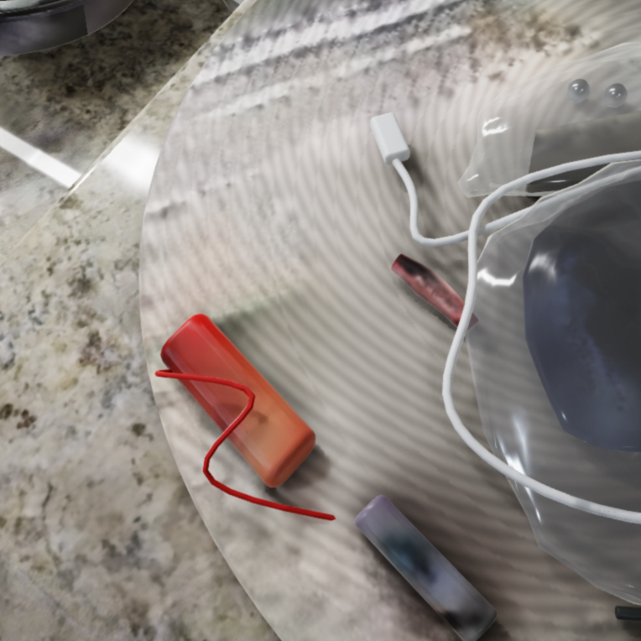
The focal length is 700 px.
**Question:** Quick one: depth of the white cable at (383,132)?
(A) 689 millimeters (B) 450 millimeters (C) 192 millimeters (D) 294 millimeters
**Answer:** (D) 294 millimeters

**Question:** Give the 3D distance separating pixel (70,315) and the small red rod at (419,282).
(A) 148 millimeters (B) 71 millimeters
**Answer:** (A) 148 millimeters

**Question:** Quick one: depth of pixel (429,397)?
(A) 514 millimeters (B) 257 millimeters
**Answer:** (B) 257 millimeters

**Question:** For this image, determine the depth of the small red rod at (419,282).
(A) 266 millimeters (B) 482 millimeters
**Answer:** (A) 266 millimeters

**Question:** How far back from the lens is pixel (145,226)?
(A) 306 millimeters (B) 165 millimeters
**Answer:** (A) 306 millimeters

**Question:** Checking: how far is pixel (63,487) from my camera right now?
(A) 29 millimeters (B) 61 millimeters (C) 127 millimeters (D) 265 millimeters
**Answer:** (D) 265 millimeters

